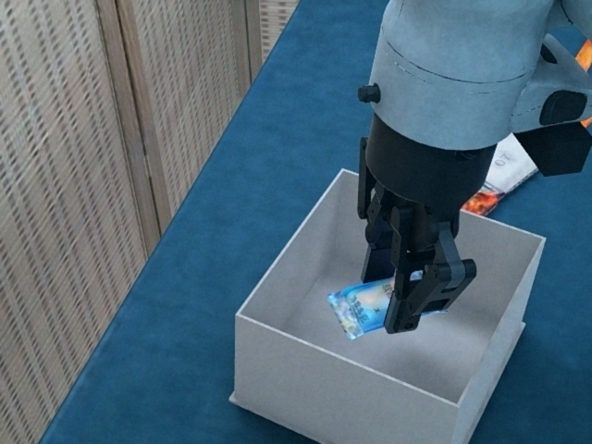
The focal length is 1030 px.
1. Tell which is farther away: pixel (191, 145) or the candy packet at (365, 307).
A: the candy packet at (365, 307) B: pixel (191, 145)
B
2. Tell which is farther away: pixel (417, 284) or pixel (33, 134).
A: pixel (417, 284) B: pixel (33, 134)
B
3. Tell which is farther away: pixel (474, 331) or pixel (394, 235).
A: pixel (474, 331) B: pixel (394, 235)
A
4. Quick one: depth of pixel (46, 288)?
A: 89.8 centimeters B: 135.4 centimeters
B
